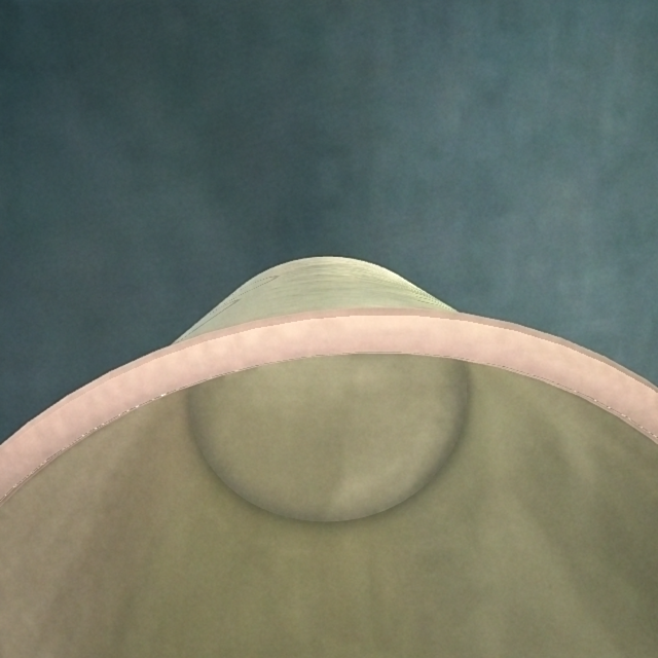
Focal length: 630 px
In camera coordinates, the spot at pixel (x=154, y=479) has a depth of 100 millimeters.
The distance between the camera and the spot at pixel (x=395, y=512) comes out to 125 millimeters.
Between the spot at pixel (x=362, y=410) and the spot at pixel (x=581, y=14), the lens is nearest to the spot at pixel (x=362, y=410).
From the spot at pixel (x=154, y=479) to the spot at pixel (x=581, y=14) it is 203 millimeters.
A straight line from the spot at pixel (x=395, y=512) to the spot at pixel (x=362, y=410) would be 22 millimeters long.
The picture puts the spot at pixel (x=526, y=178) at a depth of 219 millimeters.
